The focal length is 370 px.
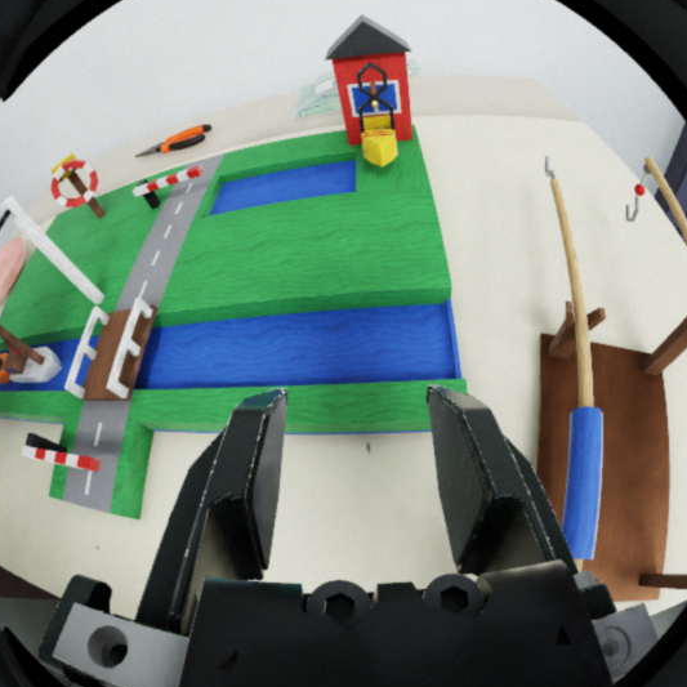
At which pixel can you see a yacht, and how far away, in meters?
[41,358], 0.298 meters

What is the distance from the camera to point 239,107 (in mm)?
587

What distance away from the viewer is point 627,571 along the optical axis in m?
0.151

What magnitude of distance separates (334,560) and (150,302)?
26.4 cm

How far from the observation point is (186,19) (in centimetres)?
43.0

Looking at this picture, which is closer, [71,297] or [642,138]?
[71,297]

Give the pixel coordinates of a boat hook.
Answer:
(584, 491)

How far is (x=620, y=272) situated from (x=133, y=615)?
1.641 feet

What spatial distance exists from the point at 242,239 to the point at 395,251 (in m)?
0.140

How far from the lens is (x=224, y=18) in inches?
17.39

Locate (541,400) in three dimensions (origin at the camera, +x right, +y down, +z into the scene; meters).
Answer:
(0.135, 0.037, 0.222)

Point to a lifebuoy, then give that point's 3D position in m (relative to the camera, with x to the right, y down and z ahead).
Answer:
[87,165], at (-0.313, -0.225, 0.338)

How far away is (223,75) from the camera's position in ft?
1.782

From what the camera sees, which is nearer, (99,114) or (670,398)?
(670,398)

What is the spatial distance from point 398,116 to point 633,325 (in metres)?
0.308

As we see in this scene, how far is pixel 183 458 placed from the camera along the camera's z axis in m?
0.249

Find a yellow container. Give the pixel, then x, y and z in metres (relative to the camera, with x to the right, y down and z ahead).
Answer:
(377,145), at (0.030, -0.174, 0.289)

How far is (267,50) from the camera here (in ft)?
1.670

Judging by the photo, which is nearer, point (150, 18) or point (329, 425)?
point (329, 425)

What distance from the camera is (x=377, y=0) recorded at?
0.427 meters

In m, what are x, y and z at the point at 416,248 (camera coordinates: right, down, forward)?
(0.058, -0.075, 0.279)
